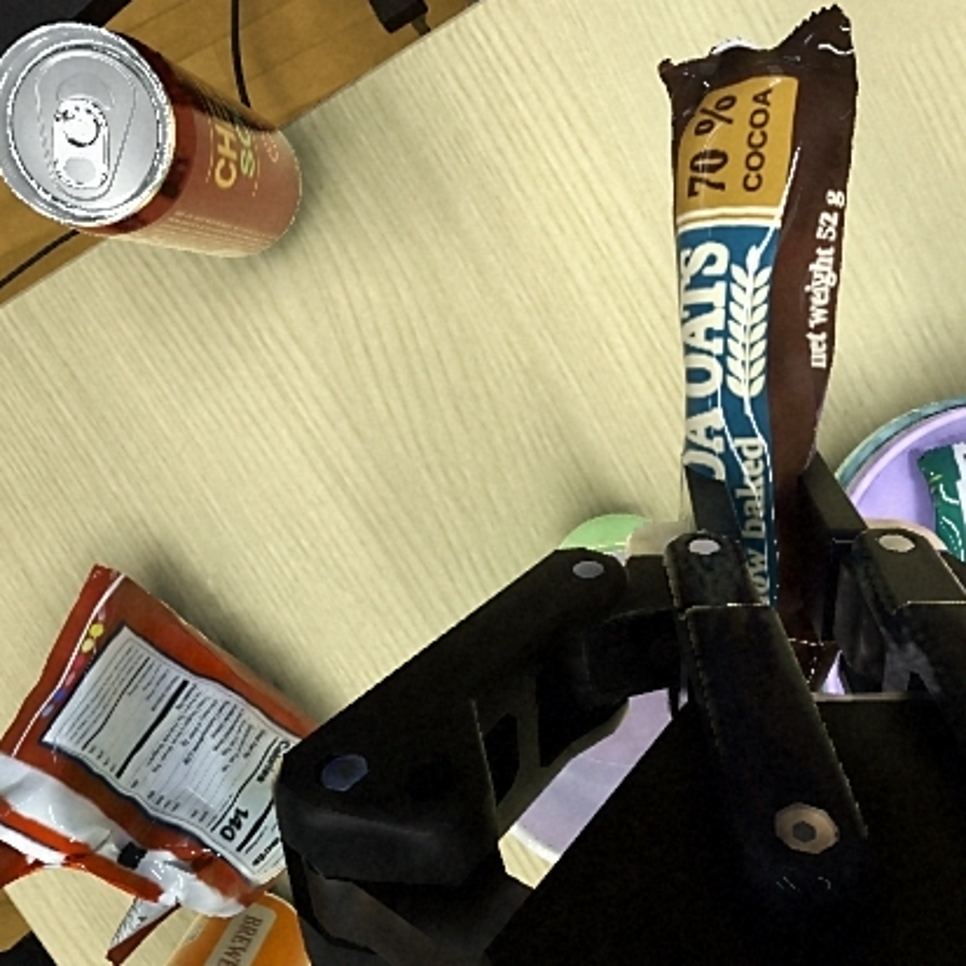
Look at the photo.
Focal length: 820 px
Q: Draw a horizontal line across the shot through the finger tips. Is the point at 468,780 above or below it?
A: In the shot, the point at 468,780 is below the finger tips.
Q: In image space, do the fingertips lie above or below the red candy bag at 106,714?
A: In the image, the fingertips are above the red candy bag at 106,714.
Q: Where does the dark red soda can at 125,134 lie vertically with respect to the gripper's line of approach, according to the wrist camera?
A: The dark red soda can at 125,134 is 2.7 inches up.
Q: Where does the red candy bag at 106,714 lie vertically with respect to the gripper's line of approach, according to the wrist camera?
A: The red candy bag at 106,714 is 5.3 inches down.
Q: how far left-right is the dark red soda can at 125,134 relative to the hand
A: 6.5 inches to the left, more or less.
